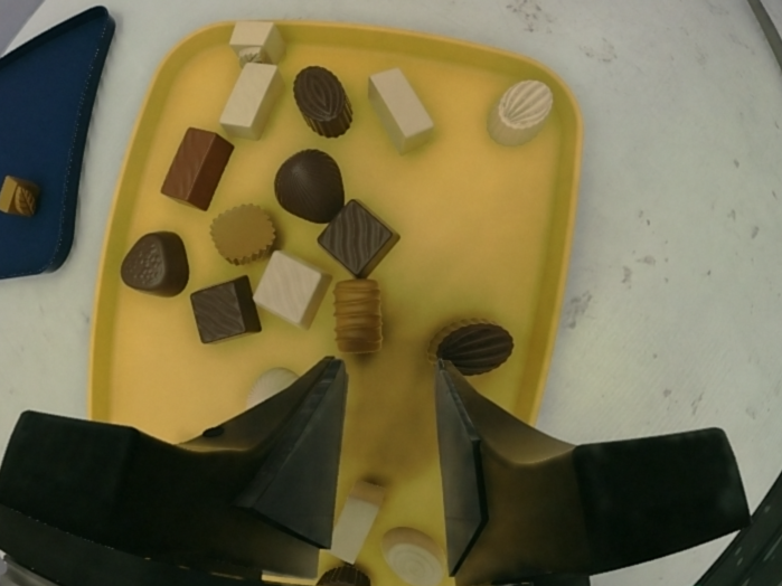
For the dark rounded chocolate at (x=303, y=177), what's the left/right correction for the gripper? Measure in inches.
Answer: Left by 1.5 inches.
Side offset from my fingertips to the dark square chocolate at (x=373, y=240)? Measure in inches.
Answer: Left by 0.3 inches.
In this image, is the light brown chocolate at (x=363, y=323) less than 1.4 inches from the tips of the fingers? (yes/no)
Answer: Yes.
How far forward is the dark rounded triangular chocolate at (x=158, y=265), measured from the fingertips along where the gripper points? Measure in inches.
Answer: 1.4 inches.
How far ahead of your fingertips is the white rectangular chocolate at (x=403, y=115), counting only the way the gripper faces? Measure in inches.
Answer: 3.2 inches.
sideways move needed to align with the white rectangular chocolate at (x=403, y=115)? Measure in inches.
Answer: Right by 0.2 inches.
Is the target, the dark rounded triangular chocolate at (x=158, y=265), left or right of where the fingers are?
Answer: Left.
